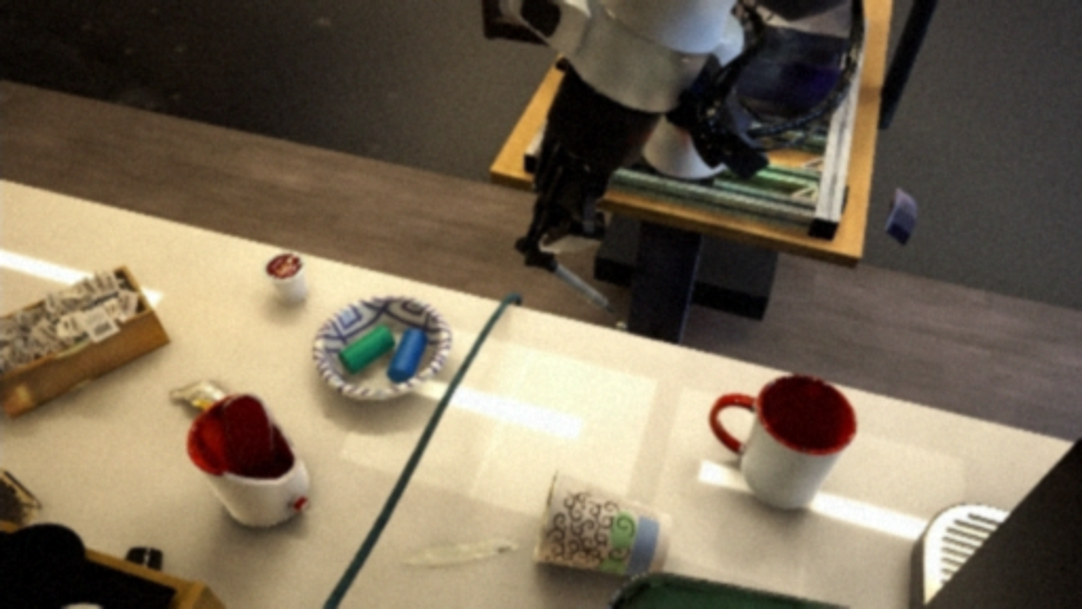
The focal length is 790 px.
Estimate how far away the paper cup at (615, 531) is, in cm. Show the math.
Physical span ≈ 11.6 cm
Endpoints: (543, 514), (669, 545)
Span in the image = √((669 - 543)² + (545 - 514)²) = 130 px
Depth = focal length × physical span / span in the image = 790 × 11.6 / 130 = 70.5 cm
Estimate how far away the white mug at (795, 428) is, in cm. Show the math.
Physical span ≈ 12.3 cm
Endpoints: (742, 465), (844, 396)
Span in the image = √((844 - 742)² + (465 - 396)²) = 123 px
Depth = focal length × physical span / span in the image = 790 × 12.3 / 123 = 79.0 cm
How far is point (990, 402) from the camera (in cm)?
193.0
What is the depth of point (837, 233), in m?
1.237
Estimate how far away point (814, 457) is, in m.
0.707
